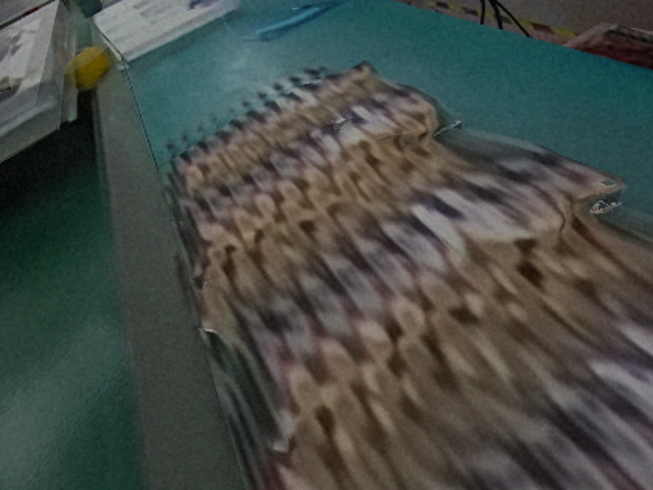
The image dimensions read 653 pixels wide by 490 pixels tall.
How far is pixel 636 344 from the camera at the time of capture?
0.14m

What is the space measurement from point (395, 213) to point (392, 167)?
3.7 cm

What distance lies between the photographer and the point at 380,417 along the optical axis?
140mm

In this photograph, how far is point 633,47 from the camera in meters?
0.58

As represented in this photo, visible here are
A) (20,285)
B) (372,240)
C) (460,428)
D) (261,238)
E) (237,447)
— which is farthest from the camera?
(20,285)

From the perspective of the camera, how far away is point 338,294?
168 millimetres

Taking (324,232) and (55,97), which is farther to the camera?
(55,97)

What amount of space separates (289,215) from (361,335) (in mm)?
83

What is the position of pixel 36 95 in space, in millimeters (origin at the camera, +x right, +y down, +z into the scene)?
(-268, -137, 307)

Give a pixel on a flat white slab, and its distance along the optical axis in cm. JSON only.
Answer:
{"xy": [146, 36], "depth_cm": 51.2}

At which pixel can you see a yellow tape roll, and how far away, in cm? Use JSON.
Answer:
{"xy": [81, 66], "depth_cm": 49.9}

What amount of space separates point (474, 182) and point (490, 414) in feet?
0.33

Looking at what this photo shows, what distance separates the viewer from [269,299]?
0.571 ft

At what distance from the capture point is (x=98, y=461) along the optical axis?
0.20 m

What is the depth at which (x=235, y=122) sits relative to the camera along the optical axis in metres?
0.29

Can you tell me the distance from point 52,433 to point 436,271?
0.23m

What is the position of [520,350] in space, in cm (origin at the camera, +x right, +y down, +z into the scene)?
(6.3, 3.4, 14.4)

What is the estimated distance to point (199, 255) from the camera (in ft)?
0.67

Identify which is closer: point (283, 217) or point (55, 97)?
point (283, 217)
